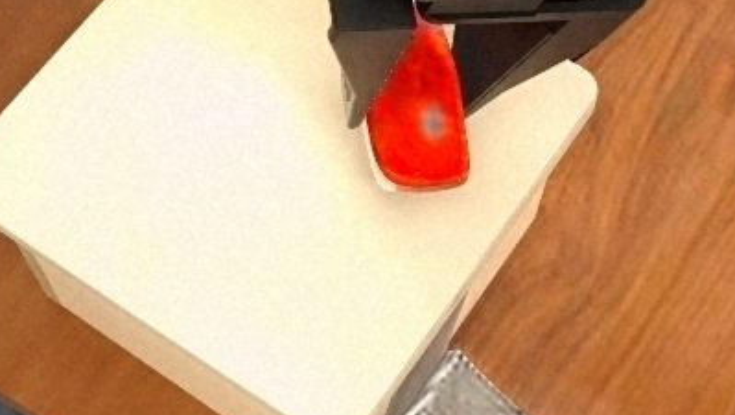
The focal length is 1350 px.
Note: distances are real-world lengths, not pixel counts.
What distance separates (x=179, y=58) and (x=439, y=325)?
12.2cm

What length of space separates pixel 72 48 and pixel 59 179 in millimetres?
47

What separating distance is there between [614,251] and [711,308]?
0.04m

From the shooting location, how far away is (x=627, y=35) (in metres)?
0.57

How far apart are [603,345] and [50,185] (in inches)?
8.50

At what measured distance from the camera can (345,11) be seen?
327 mm

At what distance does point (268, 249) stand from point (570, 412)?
5.94 inches

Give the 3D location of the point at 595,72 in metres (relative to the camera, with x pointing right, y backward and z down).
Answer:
(0.095, -0.560, -0.056)

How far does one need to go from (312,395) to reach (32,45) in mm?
237

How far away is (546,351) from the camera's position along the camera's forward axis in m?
0.51

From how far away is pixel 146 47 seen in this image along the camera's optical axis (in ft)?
1.45

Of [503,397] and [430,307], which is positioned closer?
[430,307]

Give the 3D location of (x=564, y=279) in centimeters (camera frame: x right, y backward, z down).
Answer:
(7.7, -52.2, 2.8)

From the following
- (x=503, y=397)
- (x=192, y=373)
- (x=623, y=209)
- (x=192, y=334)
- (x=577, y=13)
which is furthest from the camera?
(x=623, y=209)

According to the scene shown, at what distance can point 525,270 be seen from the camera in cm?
52.3

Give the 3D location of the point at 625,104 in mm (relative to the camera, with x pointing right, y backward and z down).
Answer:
(106, -554, -43)

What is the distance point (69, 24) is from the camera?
1.852 feet

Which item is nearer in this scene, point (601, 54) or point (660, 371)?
point (660, 371)

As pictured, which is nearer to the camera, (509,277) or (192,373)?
(192,373)

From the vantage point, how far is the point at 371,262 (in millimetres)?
412

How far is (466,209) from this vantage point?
0.42 meters

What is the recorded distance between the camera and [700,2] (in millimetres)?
575

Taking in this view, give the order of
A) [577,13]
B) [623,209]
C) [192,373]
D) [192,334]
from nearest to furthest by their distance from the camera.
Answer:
[577,13]
[192,334]
[192,373]
[623,209]
